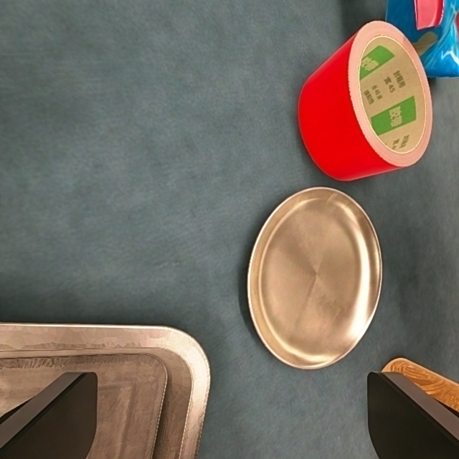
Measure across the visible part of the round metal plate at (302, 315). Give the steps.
Real size ≈ 14.1 cm
Opposite edges: (314, 187), (314, 369)
Size in the image = 369 - 187 = 182 px
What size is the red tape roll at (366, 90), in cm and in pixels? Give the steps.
Real size ≈ 8.9 cm
Opposite edges: (348, 40), (380, 172)
Size in the image = √((380 - 348)² + (172 - 40)²) = 136 px
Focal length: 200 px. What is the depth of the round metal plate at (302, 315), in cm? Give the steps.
Distance from the camera = focal length · real size / size in the image = 200 · 14.1 / 182 = 15.5 cm
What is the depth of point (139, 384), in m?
0.112
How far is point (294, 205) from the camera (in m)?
0.153
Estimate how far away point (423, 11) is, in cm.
13.6
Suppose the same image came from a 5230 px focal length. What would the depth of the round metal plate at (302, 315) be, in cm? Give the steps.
Distance from the camera = focal length · real size / size in the image = 5230 · 14.1 / 182 = 405.2 cm
